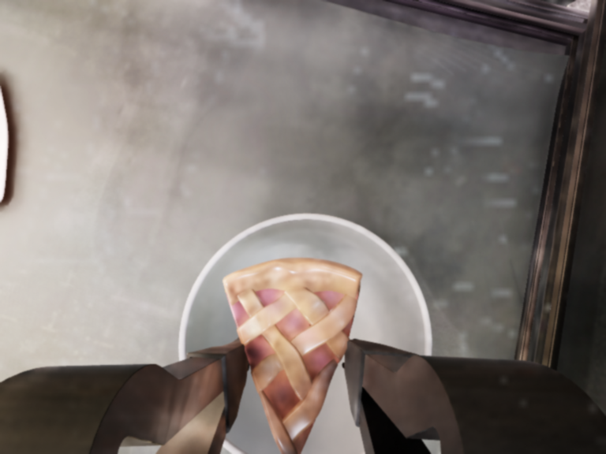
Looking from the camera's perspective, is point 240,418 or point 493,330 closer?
point 240,418

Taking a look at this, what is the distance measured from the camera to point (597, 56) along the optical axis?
0.246 m

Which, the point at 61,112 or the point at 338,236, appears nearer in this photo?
the point at 338,236

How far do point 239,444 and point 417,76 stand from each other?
325 mm

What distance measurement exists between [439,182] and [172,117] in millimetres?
267

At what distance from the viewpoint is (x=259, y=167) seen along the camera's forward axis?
25.0 cm

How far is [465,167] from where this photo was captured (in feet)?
0.826

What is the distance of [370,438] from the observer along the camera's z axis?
0.227ft

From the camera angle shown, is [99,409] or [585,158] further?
[585,158]

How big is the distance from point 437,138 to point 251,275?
0.790 feet

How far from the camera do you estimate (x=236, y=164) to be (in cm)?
25.0

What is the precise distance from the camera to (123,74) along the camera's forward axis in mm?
260

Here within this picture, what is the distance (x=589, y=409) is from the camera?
3.3 centimetres

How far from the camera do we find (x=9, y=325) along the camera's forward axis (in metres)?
0.232

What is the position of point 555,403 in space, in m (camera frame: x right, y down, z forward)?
(0.033, 0.023, 0.034)

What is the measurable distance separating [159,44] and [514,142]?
14.42 inches

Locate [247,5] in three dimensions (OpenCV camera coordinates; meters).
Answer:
(-0.057, -0.229, 0.268)
